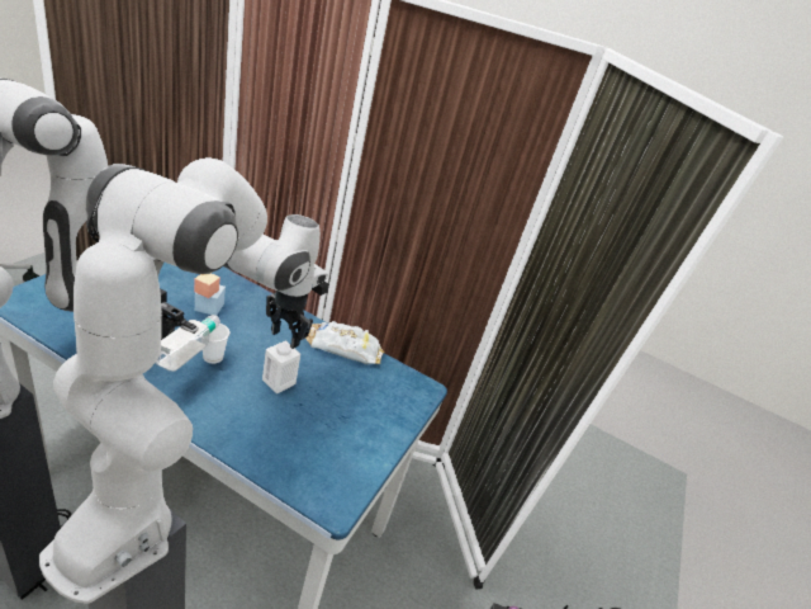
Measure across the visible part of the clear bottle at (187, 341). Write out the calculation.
Actual size ≈ 7.4 cm
Edge pixels: (177, 329), (197, 353)
Apparent size = √((197 - 177)² + (353 - 329)²) = 31 px
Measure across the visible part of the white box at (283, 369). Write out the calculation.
Actual size ≈ 8.7 cm
Edge pixels: (263, 366), (297, 371)
Apparent size = √((297 - 263)² + (371 - 366)²) = 34 px
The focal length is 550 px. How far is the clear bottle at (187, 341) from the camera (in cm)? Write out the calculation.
Depth = focal length × actual size / apparent size = 550 × 7.4 / 31 = 131.3 cm
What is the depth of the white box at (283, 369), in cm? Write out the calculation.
Depth = focal length × actual size / apparent size = 550 × 8.7 / 34 = 140.7 cm
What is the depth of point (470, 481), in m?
2.04
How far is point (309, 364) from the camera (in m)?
1.56
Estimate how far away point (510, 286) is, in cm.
182.3
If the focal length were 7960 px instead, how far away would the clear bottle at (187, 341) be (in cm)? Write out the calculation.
Depth = focal length × actual size / apparent size = 7960 × 7.4 / 31 = 1900.1 cm
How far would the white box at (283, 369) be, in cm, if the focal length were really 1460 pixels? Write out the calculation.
Depth = focal length × actual size / apparent size = 1460 × 8.7 / 34 = 373.6 cm
